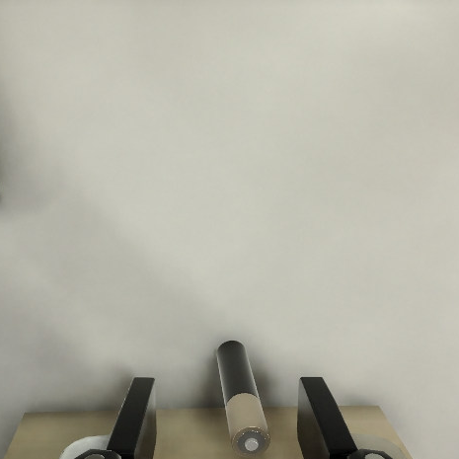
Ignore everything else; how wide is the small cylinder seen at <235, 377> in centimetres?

1.0 centimetres

